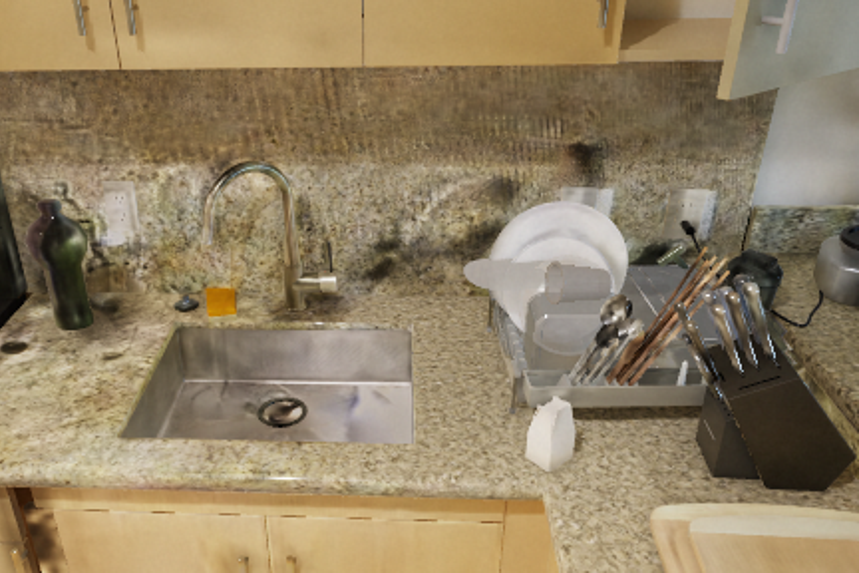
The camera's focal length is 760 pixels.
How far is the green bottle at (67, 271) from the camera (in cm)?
162.8
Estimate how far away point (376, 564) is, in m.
1.329
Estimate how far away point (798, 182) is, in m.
1.574
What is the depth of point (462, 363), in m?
1.491
